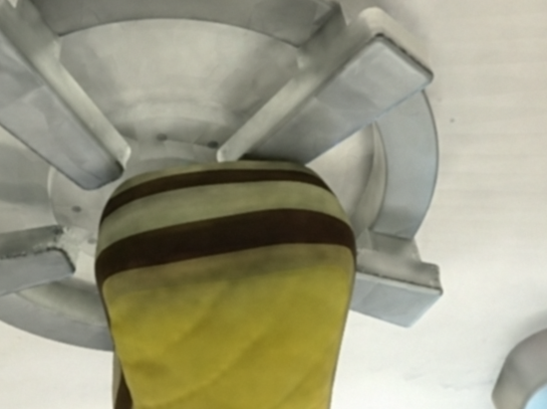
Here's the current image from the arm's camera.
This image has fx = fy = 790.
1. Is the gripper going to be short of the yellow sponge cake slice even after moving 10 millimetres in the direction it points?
Yes
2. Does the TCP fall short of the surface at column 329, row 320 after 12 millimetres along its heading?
Yes
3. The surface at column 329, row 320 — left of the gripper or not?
No
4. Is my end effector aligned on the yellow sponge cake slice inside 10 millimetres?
No
